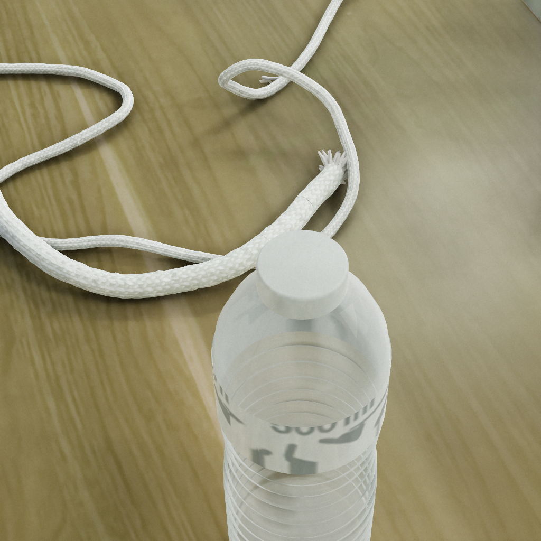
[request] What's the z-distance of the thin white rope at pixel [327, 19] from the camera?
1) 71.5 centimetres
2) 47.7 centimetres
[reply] 1
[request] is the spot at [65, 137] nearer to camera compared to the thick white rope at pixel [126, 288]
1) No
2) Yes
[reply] 1
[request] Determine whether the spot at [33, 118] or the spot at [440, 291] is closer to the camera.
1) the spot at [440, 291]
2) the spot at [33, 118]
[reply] 1
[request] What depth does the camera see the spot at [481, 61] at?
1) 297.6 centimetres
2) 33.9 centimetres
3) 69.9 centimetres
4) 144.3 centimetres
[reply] 3
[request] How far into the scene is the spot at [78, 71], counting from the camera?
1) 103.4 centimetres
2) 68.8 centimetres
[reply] 2
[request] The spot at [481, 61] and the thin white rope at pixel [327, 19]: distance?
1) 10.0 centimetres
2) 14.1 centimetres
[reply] 1
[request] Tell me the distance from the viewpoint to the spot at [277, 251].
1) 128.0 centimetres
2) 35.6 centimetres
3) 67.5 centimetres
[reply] 2
